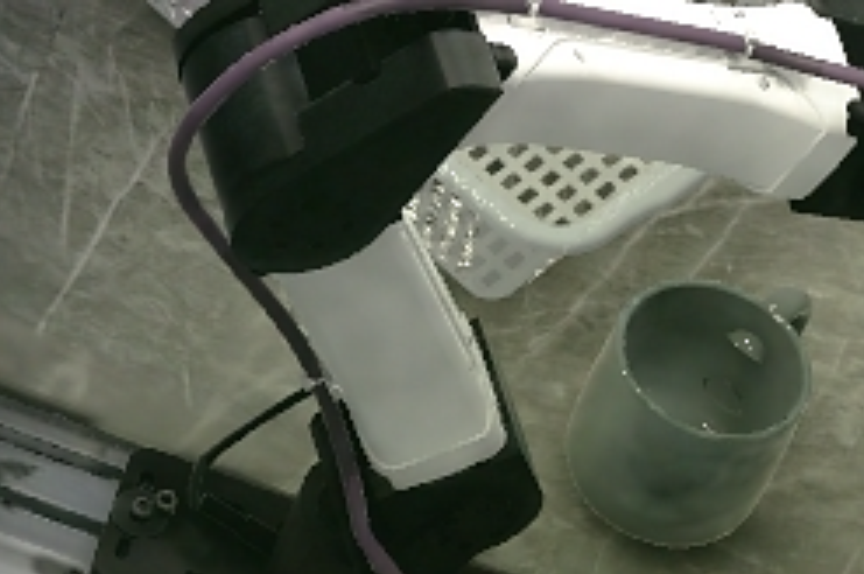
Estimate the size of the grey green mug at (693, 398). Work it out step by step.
Physical span ≈ 11.6 cm
Opposite edges: (626, 533), (747, 291)
Span in the image = √((747 − 626)² + (533 − 291)²) = 271 px
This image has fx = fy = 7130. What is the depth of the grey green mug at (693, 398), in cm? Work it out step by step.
Depth = focal length × physical span / span in the image = 7130 × 11.6 / 271 = 305.2 cm
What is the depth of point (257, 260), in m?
2.669
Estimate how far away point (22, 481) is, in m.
2.992
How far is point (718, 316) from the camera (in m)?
3.065
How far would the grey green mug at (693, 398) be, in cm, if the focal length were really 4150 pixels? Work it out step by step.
Depth = focal length × physical span / span in the image = 4150 × 11.6 / 271 = 177.6 cm
